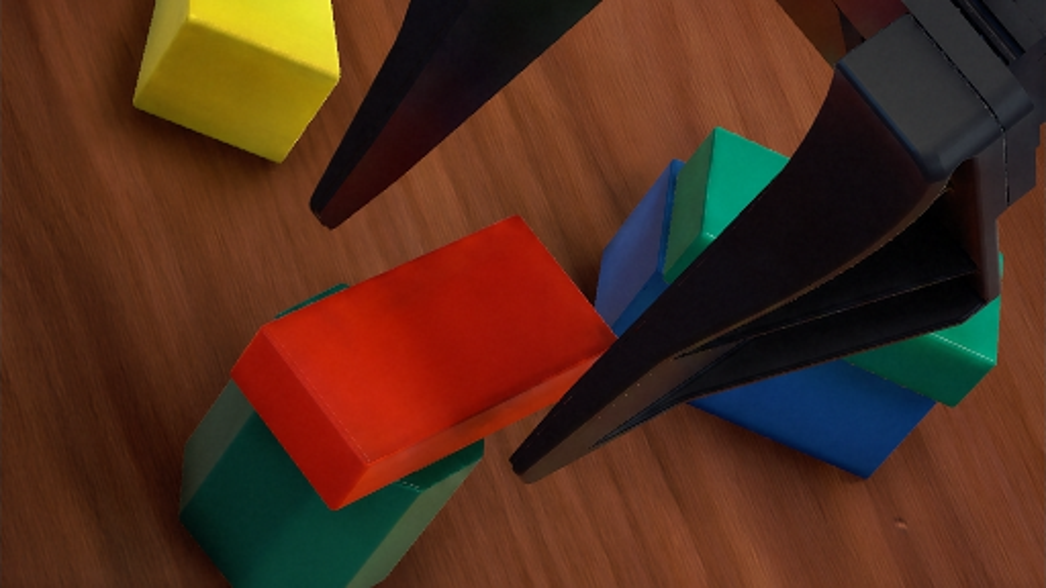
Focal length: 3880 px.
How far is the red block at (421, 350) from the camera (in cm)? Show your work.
True size ≈ 3.1 cm
Edge pixels: (382, 271), (467, 444)
Size in pixels = √((467 - 382)² + (444 - 271)²) = 193 px
Distance from the camera = focal length × true size / size in pixels = 3880 × 3.1 / 193 = 62.3 cm
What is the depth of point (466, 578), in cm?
66.7
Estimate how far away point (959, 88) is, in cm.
51.5
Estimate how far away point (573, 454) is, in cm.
60.7
